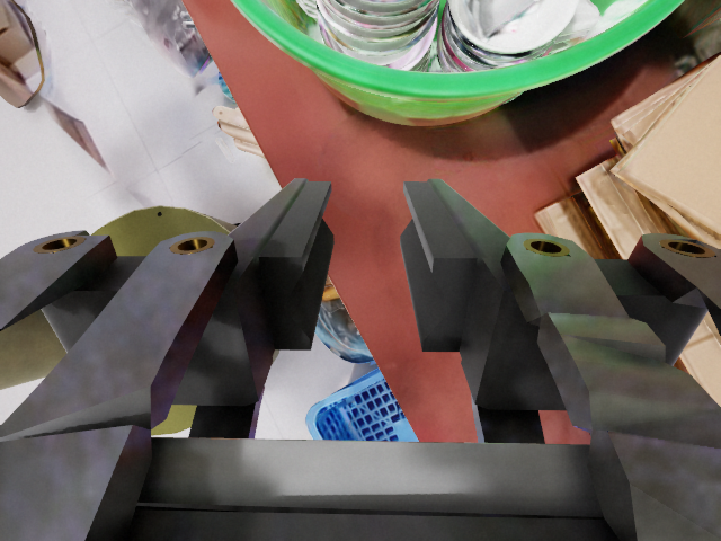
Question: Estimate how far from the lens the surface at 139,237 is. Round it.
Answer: About 32 inches.

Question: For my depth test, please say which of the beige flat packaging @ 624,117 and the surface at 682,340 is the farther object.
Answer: The beige flat packaging @ 624,117.

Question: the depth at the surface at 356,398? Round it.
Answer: About 33 inches.

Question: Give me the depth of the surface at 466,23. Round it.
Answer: About 10 inches.

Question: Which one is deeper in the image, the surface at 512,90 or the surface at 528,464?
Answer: The surface at 512,90.

